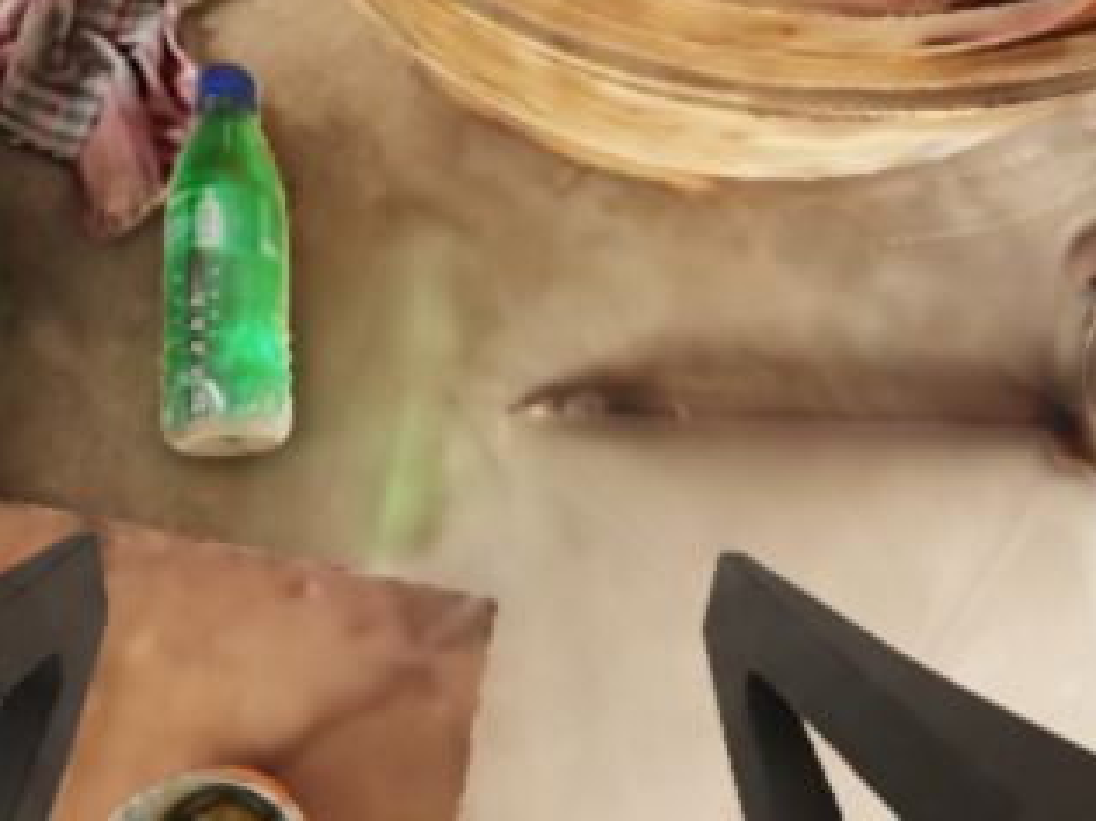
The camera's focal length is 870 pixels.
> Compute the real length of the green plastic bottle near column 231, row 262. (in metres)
0.164 meters.
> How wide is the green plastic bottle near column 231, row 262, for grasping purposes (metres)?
0.051 meters.
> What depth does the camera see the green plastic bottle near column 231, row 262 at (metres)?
0.360 meters.
